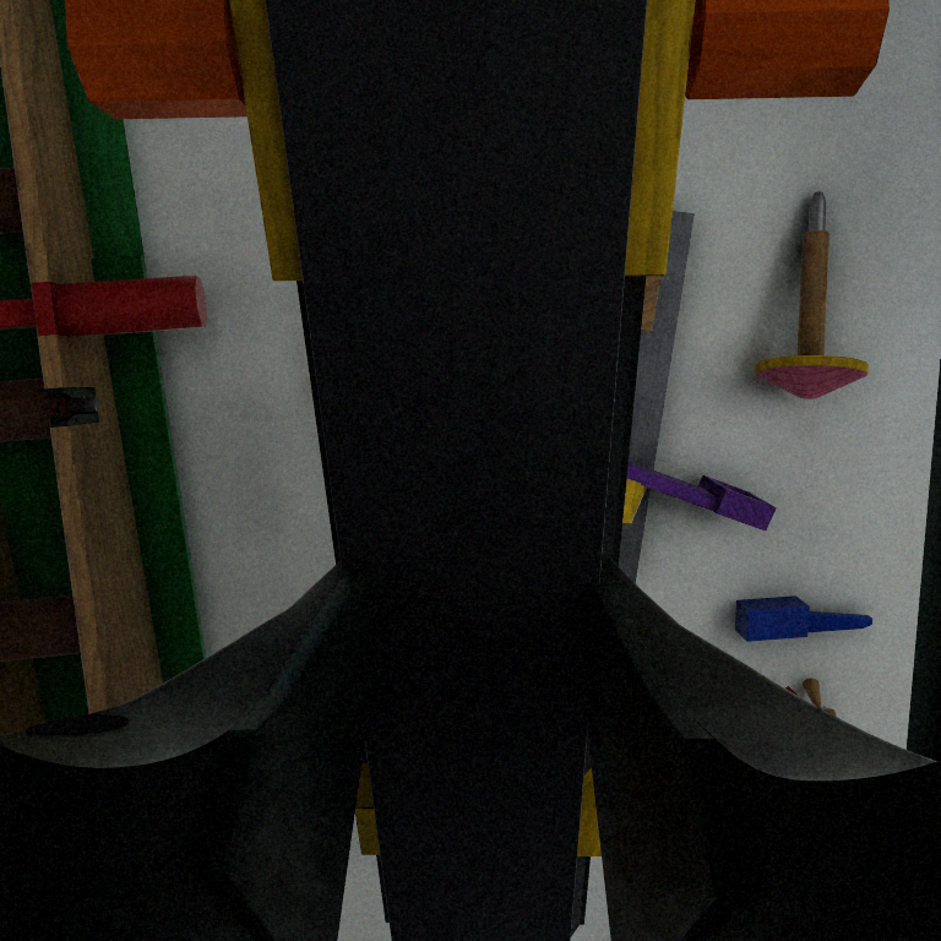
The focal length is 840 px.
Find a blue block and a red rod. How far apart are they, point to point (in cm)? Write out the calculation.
Blue block: pixel (768, 610), depth ~ 34.9 cm
Red rod: pixel (123, 313), depth ~ 26.1 cm
Difference in the image plane ~ 25.5 cm
Depth difference = 34.9 - 26.1 = 8.8 cm
Straight-line distance = sqrt(difference in the image plane**2 + depth difference**2) = sqrt(25.5**2 + 8.8**2) = 27.0 cm
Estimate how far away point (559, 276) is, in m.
0.099
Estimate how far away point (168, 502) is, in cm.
31.7
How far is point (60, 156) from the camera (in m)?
0.275
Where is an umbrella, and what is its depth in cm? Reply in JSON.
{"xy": [789, 374], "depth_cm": 30.8}
